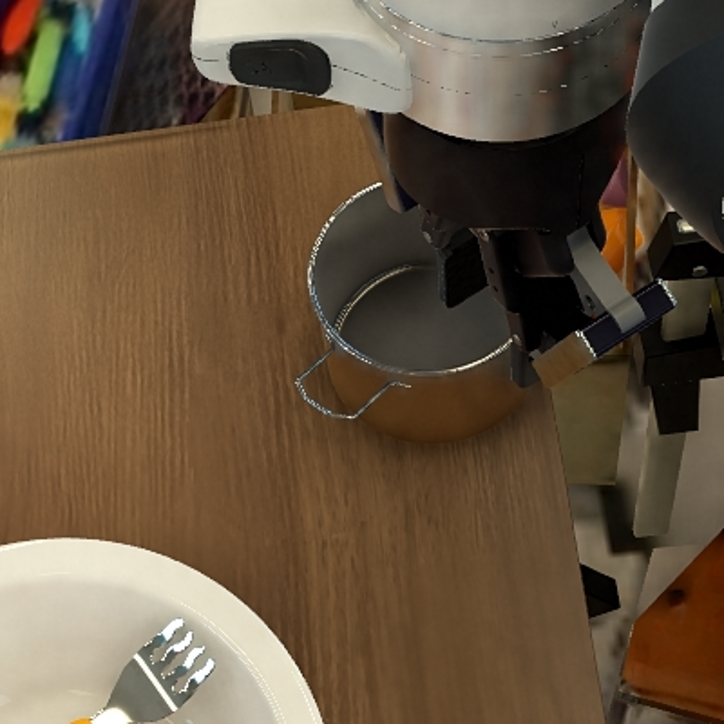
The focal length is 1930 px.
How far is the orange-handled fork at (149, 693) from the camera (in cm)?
73.1
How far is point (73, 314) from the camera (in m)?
0.847
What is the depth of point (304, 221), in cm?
85.0
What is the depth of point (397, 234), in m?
0.807
